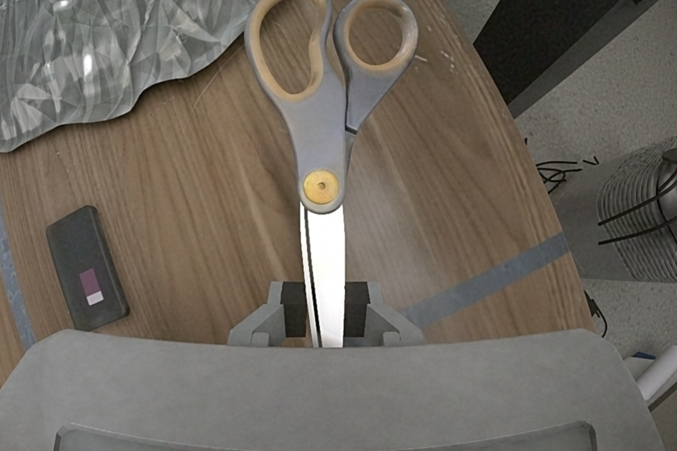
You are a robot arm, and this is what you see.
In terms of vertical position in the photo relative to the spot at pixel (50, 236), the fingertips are further down.
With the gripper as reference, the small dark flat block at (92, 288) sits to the left.
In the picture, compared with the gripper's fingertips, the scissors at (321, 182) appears higher.
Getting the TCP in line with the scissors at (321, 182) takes 0 cm to the left and 5 cm up.
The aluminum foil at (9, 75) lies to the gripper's left.
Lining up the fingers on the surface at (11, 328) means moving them 30 cm to the left and 13 cm down.
